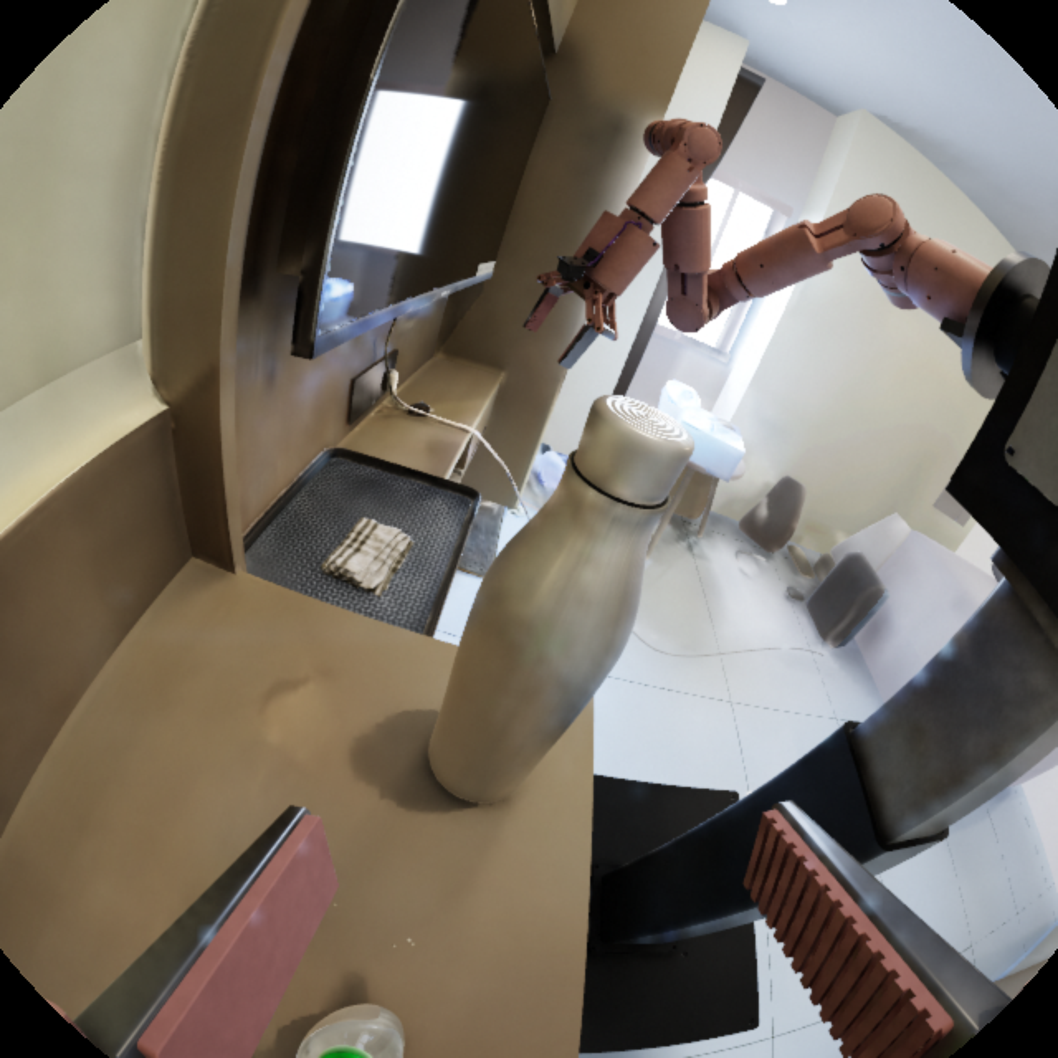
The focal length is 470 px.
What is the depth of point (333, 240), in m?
0.312
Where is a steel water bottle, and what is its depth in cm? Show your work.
Pixel: (516, 698)
Edge pixels: (473, 603), (612, 668)
Size in pixels = √((612 − 473)² + (668 − 603)²) = 153 px
Real size ≈ 8.1 cm
Depth = focal length × real size / size in pixels = 470 × 8.1 / 153 = 24.9 cm
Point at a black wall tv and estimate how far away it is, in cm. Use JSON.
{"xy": [400, 81], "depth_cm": 26.2}
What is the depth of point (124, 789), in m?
0.224
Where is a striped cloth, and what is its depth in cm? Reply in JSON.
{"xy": [371, 543], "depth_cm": 61.1}
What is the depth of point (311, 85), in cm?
27.4
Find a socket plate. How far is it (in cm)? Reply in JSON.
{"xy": [372, 376], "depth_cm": 84.2}
